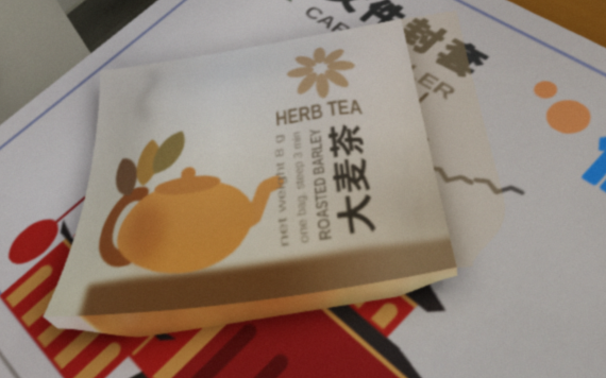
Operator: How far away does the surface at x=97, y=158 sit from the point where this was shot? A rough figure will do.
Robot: 21 cm
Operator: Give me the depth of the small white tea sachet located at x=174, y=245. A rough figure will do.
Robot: 18 cm
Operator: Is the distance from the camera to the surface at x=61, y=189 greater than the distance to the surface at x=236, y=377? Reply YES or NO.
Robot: YES
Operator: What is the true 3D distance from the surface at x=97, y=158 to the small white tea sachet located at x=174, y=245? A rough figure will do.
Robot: 5 cm
